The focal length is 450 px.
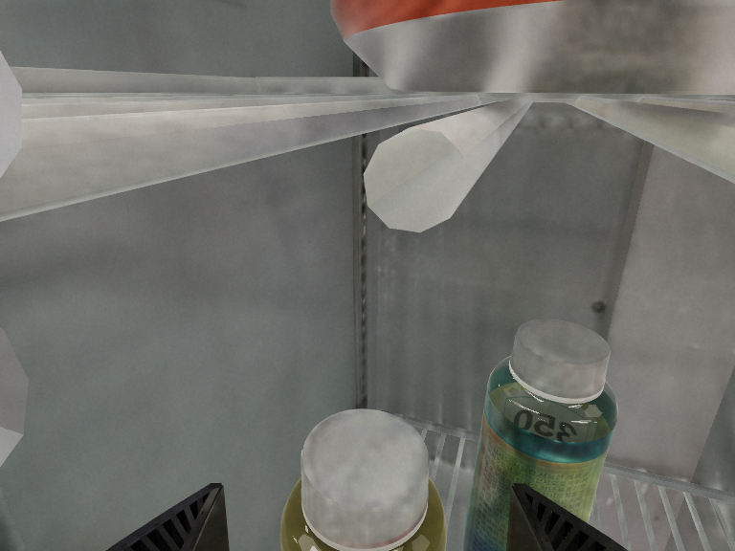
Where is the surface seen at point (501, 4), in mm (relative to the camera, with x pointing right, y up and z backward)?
(9, 18, -30)

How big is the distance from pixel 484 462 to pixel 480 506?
26mm

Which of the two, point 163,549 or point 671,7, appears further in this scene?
point 163,549

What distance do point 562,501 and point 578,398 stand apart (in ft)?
0.168

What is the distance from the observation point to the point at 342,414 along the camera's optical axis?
14.9 cm

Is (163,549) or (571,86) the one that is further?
(163,549)

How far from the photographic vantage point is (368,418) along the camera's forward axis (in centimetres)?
14.7

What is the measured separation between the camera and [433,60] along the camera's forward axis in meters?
0.039

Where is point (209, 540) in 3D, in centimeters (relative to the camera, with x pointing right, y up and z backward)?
(-3.4, -5.7, -9.6)

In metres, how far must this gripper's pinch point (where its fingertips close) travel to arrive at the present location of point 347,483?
0.010

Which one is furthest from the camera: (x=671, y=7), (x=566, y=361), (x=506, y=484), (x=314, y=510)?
(x=506, y=484)

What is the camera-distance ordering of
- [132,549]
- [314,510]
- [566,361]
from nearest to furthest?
[132,549] < [314,510] < [566,361]

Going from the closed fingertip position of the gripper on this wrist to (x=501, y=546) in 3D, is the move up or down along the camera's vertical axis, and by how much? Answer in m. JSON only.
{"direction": "down", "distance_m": 0.072}

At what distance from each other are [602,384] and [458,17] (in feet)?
0.633

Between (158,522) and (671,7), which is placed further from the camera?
(158,522)

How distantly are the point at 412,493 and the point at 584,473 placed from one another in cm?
11.1

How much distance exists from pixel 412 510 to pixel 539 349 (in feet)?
0.309

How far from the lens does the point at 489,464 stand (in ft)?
0.693

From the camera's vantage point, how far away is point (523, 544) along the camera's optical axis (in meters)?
0.097

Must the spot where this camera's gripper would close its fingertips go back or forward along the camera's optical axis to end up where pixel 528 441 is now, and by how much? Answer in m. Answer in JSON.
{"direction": "forward", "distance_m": 0.074}

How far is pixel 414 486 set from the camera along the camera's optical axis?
123 millimetres

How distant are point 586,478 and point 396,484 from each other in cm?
11.7

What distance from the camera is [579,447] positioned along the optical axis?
184 mm

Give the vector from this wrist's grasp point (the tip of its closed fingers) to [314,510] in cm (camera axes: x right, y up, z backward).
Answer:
(-1.5, -0.6, -1.0)

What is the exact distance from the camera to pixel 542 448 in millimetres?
187

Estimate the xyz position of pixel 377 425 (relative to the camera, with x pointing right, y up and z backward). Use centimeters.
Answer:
(0.3, -4.9, -14.5)

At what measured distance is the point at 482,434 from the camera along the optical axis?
0.218m
